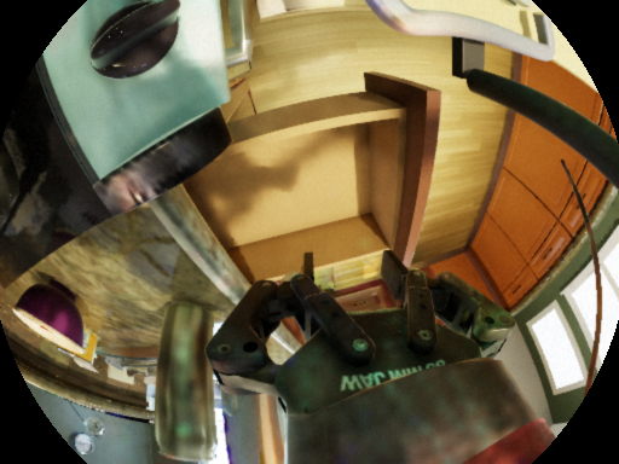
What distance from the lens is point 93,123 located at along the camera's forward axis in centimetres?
6.8

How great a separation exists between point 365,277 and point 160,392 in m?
1.991

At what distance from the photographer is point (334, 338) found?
0.074 meters

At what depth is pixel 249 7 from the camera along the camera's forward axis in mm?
155

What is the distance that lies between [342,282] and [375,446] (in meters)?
2.011

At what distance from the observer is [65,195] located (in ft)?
0.279

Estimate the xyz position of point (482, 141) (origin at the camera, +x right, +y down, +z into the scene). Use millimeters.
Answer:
(1196, -621, 1109)

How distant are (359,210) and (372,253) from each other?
9.1cm

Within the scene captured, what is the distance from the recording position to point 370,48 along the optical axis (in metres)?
0.717

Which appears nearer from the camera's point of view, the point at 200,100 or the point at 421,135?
the point at 200,100

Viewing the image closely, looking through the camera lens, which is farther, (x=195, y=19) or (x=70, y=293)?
(x=70, y=293)

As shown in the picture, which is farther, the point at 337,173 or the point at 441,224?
the point at 441,224

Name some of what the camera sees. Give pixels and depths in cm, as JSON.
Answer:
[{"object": "bowl", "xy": [67, 294], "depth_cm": 14.7}, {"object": "stove knob", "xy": [142, 52], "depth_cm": 6.2}, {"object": "tall can", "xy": [179, 340], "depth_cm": 15.8}]

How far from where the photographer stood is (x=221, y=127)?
12.0cm

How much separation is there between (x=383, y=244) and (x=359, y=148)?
0.516 feet

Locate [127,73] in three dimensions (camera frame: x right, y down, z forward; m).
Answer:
(-0.093, -0.081, 0.064)

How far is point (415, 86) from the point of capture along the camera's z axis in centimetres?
15.5

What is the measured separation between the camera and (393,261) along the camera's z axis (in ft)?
0.466
